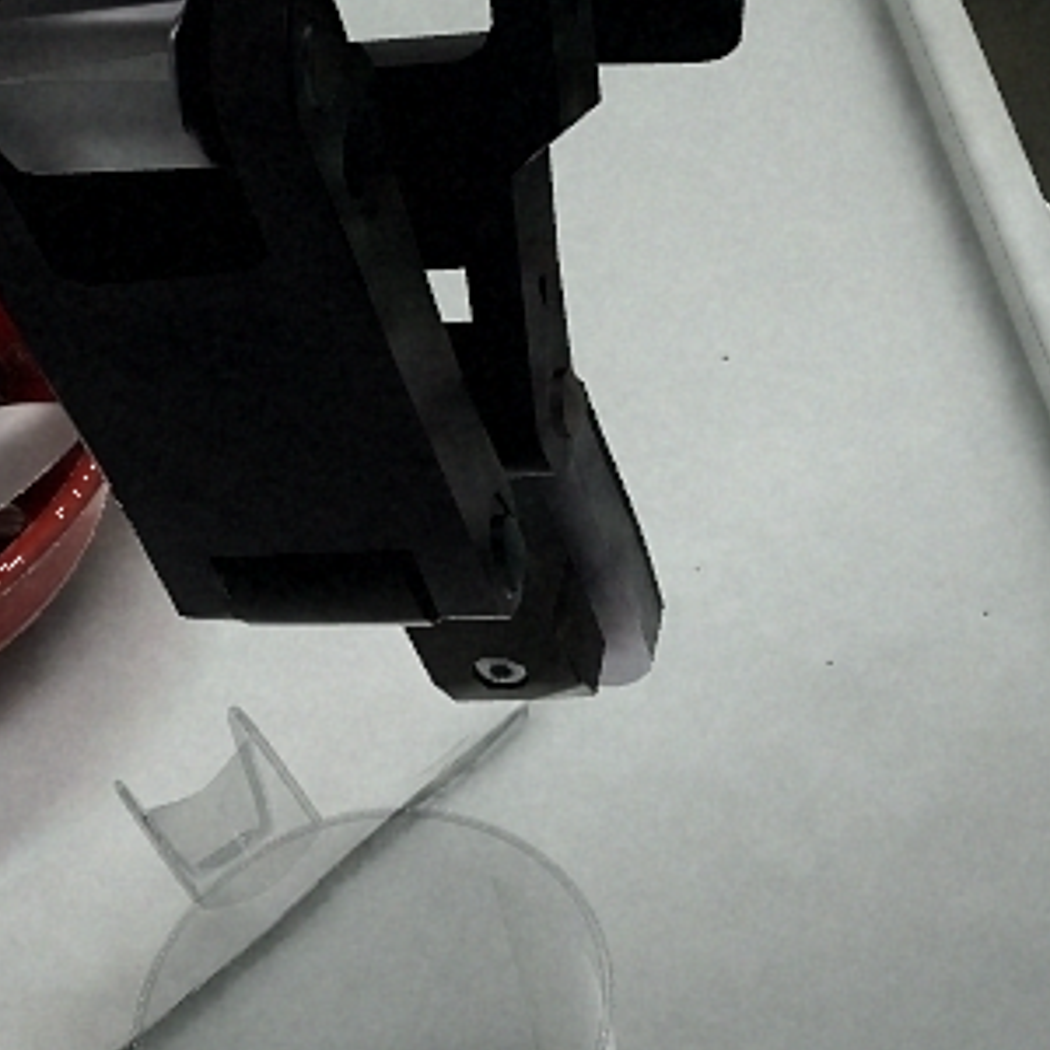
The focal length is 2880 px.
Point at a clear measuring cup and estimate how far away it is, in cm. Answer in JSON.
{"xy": [502, 957], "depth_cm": 53.4}
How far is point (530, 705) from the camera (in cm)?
61.8
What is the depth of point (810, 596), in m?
0.623
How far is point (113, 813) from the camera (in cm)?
61.4
